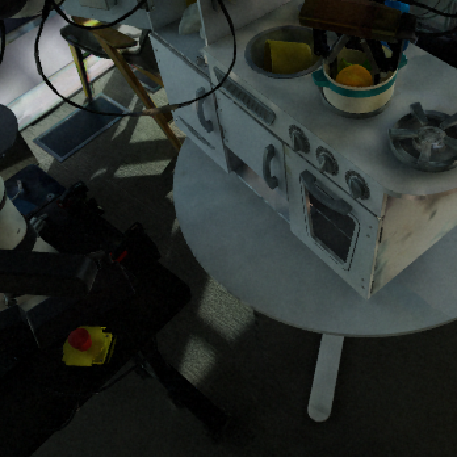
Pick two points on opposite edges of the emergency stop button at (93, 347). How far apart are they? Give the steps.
True size ≈ 10.1 cm
Opposite edges: (60, 346), (115, 349)
Size in the image = sqrt((115 - 60)^2 + (349 - 346)^2) = 55 px
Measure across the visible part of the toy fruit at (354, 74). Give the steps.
True size ≈ 5.3 cm
Opposite edges: (339, 73), (371, 77)
Size in the image = sqrt((371 - 339)^2 + (77 - 73)^2) = 32 px
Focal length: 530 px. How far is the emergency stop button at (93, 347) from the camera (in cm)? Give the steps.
Depth = focal length * true size / size in the image = 530 * 10.1 / 55 = 97.3 cm
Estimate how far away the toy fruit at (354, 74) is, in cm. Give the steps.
Depth = focal length * true size / size in the image = 530 * 5.3 / 32 = 87.8 cm
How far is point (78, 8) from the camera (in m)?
1.305
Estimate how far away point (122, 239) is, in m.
1.220
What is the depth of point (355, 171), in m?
0.886
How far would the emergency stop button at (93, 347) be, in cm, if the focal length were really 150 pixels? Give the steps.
Depth = focal length * true size / size in the image = 150 * 10.1 / 55 = 27.5 cm
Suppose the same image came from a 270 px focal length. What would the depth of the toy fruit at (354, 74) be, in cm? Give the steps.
Depth = focal length * true size / size in the image = 270 * 5.3 / 32 = 44.7 cm
